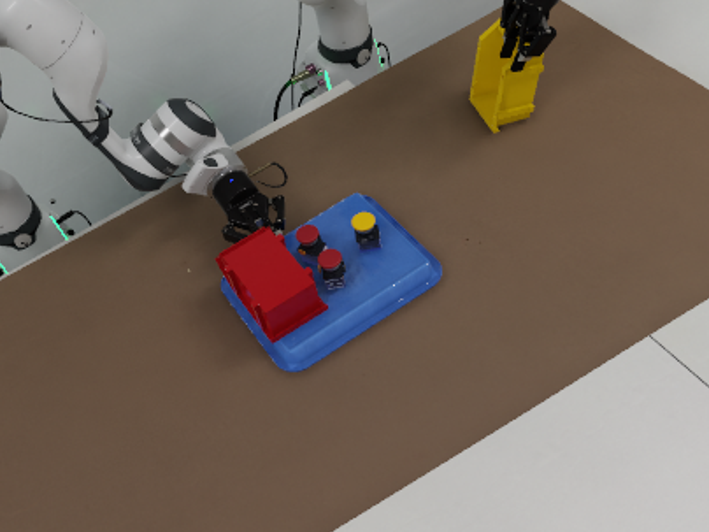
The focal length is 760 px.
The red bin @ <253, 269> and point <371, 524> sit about 0.4m from each other.
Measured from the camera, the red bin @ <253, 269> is 1.2m away.
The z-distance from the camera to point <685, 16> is 1.6m.
